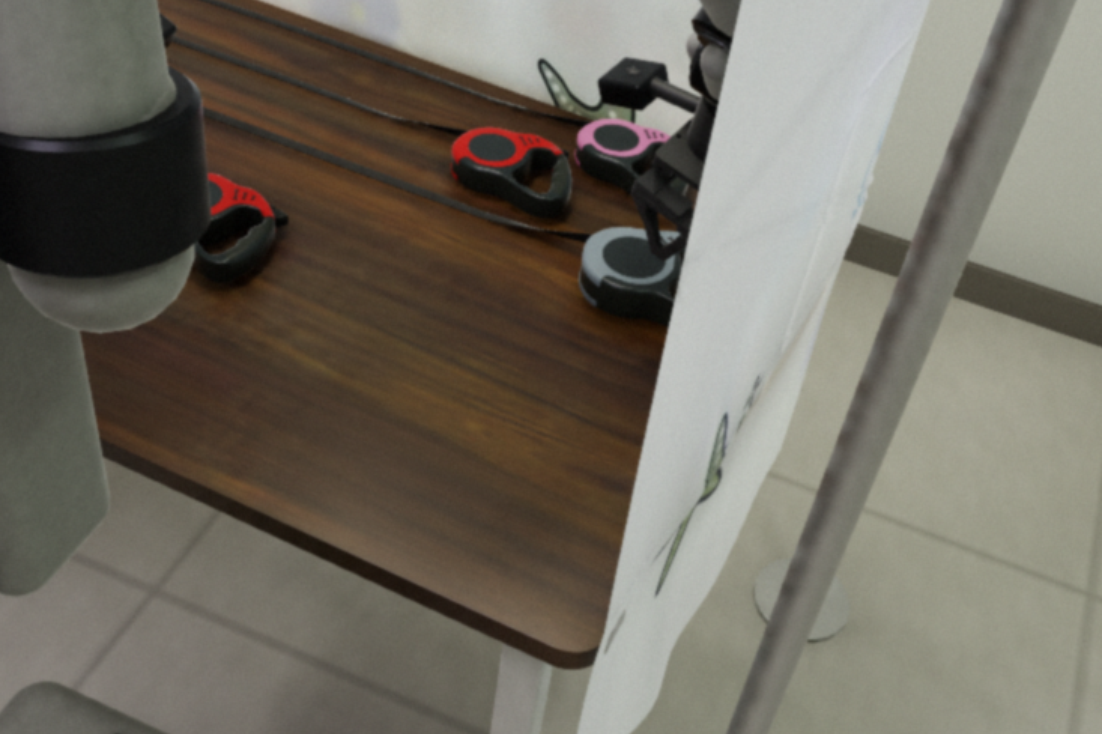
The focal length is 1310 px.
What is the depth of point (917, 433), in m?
2.14
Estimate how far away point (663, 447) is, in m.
0.80
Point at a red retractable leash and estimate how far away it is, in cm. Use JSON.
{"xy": [504, 176], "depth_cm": 122.9}
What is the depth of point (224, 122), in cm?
128.3
